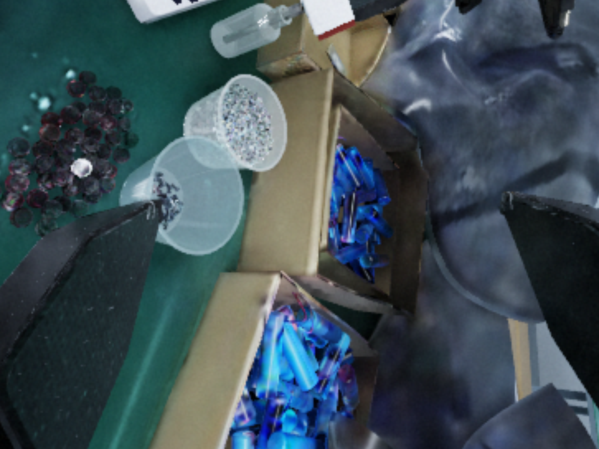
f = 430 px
I want to know how far the spot at pixel [586, 297] is from the camera. In centimetres, please. Just the number. 7.5
Compared to the spot at pixel [515, 228], how much farther from the lens is the spot at pixel [78, 51] in centimetres? Just the number. 15.2
Which one is closer to the lens, the spot at pixel [294, 233] or the spot at pixel [403, 443], in this image? spot at pixel [294, 233]
I'm trying to tell which is farther from the camera, the spot at pixel [487, 335] or the spot at pixel [464, 10]. spot at pixel [487, 335]
